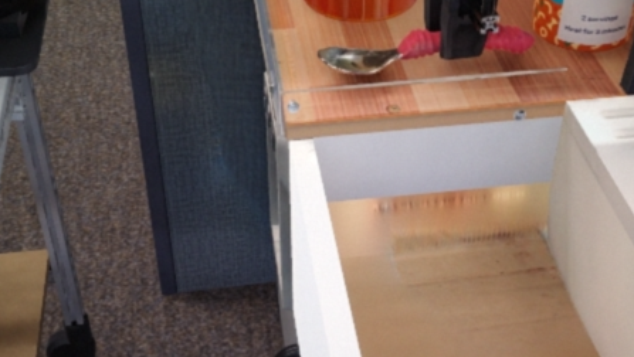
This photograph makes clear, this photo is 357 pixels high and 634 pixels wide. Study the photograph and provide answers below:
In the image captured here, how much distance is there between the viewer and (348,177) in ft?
1.870

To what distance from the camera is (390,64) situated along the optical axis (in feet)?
1.919

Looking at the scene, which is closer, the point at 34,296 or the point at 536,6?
the point at 536,6

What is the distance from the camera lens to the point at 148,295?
115.7 cm

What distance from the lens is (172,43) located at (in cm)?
96.3

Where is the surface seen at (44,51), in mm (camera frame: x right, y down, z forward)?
(-456, -213, 1584)

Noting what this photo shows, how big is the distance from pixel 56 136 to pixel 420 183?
3.079 ft

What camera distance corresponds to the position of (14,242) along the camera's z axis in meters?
1.228

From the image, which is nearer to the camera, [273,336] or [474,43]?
[474,43]

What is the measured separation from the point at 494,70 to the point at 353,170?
0.347 feet

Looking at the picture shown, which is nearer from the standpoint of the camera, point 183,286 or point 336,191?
point 336,191

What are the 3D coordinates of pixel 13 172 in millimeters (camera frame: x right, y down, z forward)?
(-429, -9, 1339)

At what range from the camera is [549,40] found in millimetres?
601

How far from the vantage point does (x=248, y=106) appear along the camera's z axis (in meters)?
1.022

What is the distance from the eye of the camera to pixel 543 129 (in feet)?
1.860

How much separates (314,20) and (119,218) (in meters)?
0.706

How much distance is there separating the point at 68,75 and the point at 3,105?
1005 millimetres
